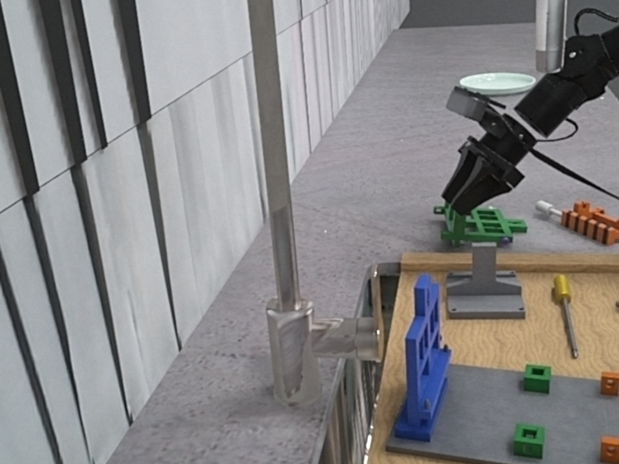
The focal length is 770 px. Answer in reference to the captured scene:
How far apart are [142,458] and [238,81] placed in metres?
0.562

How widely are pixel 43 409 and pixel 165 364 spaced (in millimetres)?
237

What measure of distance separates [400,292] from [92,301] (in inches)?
16.82

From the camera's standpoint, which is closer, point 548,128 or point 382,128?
point 548,128

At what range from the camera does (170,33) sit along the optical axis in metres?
0.848

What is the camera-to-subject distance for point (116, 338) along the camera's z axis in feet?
2.353

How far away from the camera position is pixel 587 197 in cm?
120.8

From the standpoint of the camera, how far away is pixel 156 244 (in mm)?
804

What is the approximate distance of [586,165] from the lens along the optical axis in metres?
1.355

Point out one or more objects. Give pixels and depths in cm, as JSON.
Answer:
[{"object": "light green plate", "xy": [474, 81], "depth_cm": 204.2}]

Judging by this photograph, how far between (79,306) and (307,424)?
0.234 metres

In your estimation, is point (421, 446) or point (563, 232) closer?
point (421, 446)

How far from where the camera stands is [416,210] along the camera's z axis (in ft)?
3.987

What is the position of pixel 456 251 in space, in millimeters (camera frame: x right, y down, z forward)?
(202, 27, 1057)

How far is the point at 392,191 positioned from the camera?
130.3 centimetres

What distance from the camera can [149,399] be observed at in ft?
2.571

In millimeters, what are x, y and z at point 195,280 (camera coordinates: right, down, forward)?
(-134, 57, 916)
